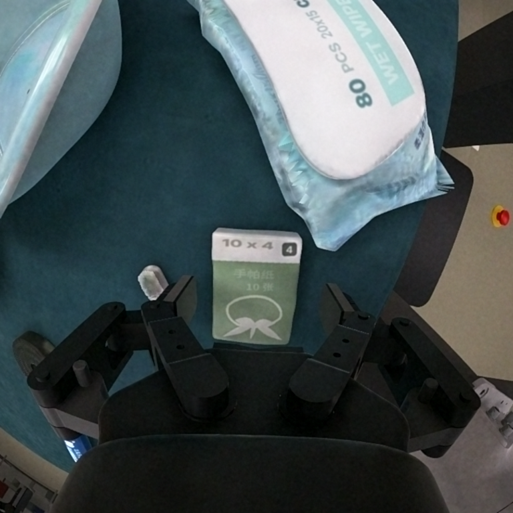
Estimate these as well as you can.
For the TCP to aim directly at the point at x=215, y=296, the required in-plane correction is 28 millimeters to the left and 7 millimeters down.
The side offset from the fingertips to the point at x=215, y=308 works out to 28 millimeters to the left.
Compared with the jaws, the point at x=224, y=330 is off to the left.
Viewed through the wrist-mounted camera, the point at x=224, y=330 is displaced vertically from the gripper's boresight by 32 millimeters down.
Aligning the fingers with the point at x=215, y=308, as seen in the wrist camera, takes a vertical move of 15 millimeters down.
